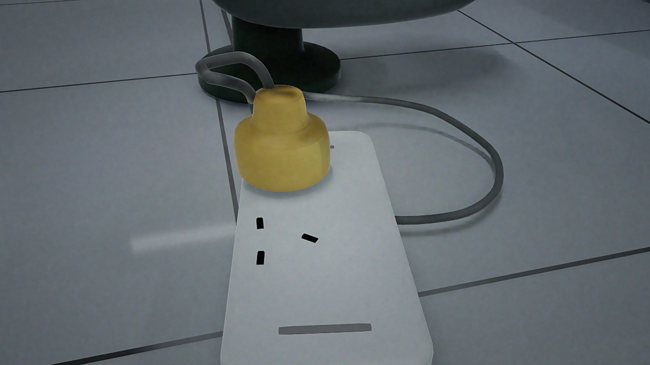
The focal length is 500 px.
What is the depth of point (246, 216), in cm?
21.2
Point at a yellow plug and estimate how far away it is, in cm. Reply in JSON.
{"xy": [279, 117], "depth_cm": 21.1}
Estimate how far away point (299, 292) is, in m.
0.176
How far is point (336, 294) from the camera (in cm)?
17.5
